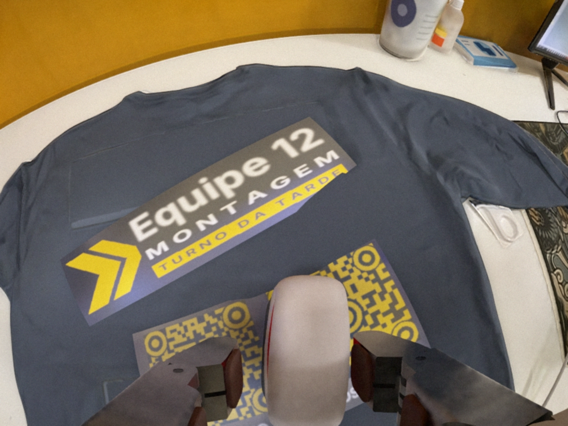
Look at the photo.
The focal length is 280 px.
The navy long sleeve shirt at (421,224) has a depth from the camera of 24 cm.
The surface at (62,371) has a depth from the camera of 18 cm.
The surface at (350,120) has a depth from the camera of 30 cm.
